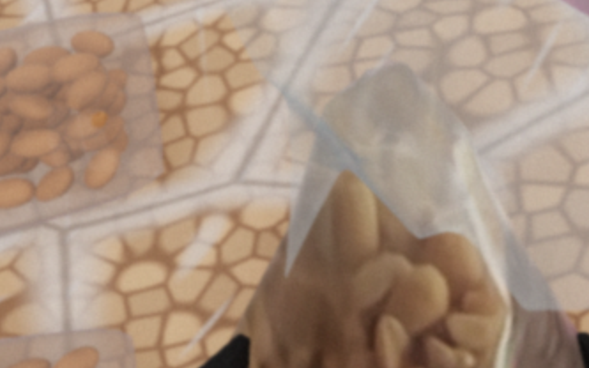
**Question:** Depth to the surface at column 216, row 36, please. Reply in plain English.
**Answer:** Along the camera's viewing axis, the surface at column 216, row 36 is 6.8in out.

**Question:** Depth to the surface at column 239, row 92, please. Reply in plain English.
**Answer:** Along the camera's viewing axis, the surface at column 239, row 92 is 6.5in out.

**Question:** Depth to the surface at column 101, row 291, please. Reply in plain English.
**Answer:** Along the camera's viewing axis, the surface at column 101, row 291 is 6.7in out.

